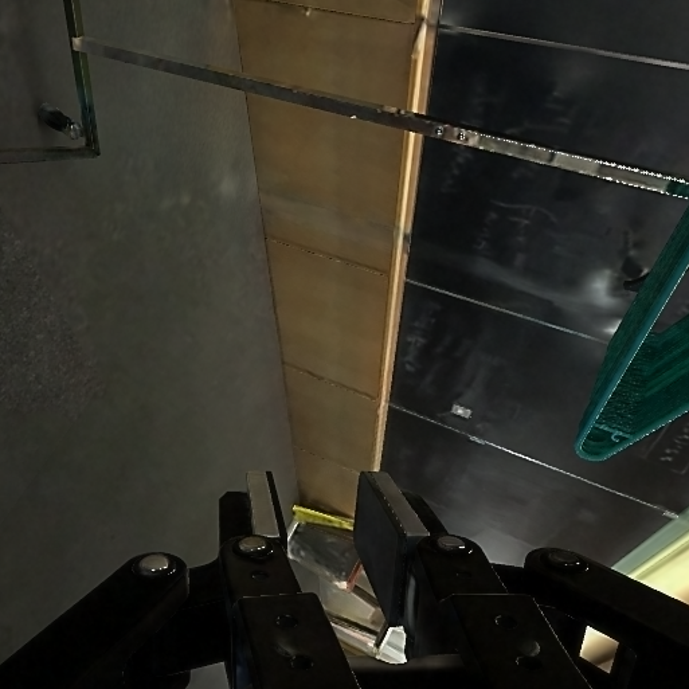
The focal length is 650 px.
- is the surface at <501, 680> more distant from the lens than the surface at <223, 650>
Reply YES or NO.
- NO
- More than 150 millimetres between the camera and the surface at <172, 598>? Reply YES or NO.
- NO
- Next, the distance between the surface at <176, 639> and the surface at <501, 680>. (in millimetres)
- 54 millimetres
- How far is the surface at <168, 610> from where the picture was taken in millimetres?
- 99 millimetres
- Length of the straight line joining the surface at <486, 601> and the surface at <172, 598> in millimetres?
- 49 millimetres
